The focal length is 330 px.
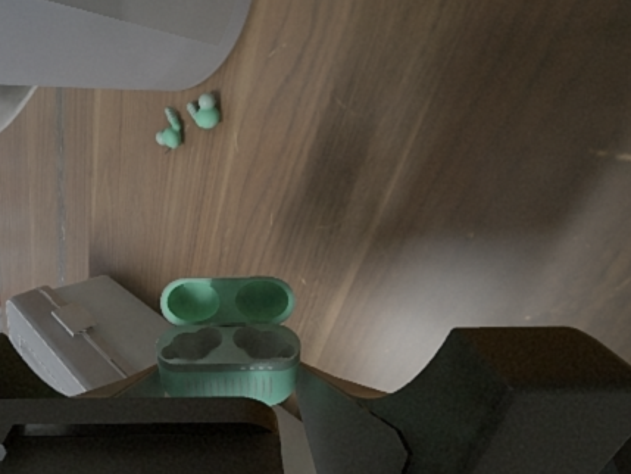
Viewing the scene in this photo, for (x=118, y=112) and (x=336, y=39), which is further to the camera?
(x=118, y=112)

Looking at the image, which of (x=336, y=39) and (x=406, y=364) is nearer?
(x=336, y=39)

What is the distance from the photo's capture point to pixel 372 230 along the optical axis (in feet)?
0.654

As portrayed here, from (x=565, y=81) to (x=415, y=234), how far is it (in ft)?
0.270

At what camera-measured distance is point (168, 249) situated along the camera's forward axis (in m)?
0.275

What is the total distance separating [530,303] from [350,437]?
121 mm

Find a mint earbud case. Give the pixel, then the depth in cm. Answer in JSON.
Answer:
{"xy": [230, 351], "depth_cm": 13.0}

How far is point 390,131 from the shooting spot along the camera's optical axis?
0.182m

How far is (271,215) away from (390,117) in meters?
0.093

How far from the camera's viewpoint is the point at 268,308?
15.5cm

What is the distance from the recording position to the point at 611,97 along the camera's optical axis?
0.153 m

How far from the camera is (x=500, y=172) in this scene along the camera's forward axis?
17.1cm

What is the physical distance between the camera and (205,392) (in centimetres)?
12.9

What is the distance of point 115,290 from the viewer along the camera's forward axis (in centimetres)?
30.9

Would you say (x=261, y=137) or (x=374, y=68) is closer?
(x=374, y=68)

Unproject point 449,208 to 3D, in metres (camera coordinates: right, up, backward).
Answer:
(0.058, 0.015, -0.182)

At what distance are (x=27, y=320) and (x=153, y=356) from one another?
0.118m

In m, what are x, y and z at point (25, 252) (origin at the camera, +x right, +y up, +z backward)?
(-0.478, -0.029, -0.426)
